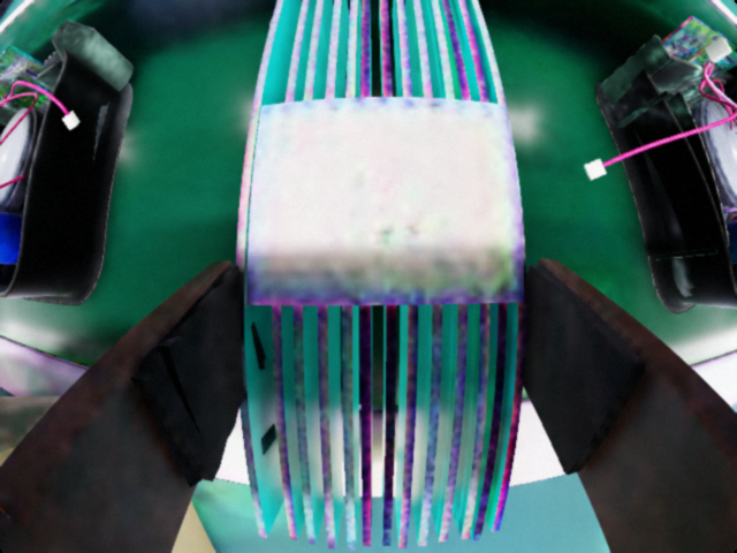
How much farther into the scene does the spot at pixel (621, 270) lie than the spot at pixel (321, 389)?
(a) 1.6 in (b) 2.8 in
a

How much farther into the scene does the spot at pixel (503, 525) lie than the spot at pixel (440, 224)?
(a) 1.5 in (b) 0.8 in
a

What distance separates the spot at pixel (700, 293) from the camera?
(a) 5.3 in (b) 1.8 in (c) 3.1 in
c

